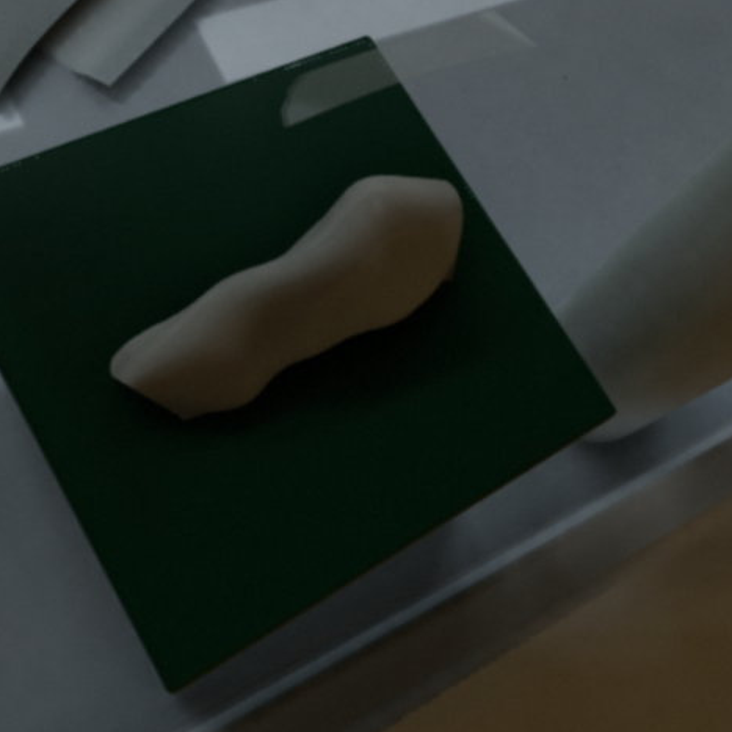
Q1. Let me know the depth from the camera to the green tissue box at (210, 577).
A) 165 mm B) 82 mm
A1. A) 165 mm

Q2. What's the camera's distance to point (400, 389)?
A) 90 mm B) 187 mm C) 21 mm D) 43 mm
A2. B) 187 mm

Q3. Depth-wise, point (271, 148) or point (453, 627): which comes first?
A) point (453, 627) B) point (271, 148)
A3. B) point (271, 148)

